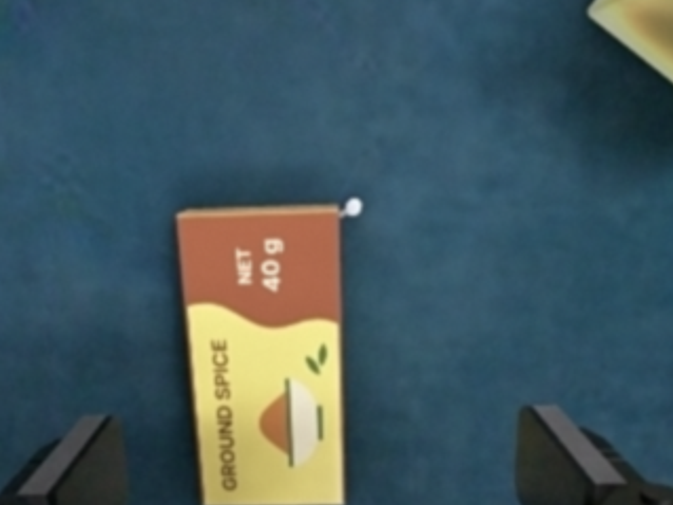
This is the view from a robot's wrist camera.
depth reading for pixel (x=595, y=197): 272mm
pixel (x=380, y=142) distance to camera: 268mm
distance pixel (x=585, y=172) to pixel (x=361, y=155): 85mm
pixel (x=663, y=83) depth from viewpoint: 266mm
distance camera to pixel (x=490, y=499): 291mm
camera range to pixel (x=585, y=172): 270mm
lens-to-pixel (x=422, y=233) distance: 273mm
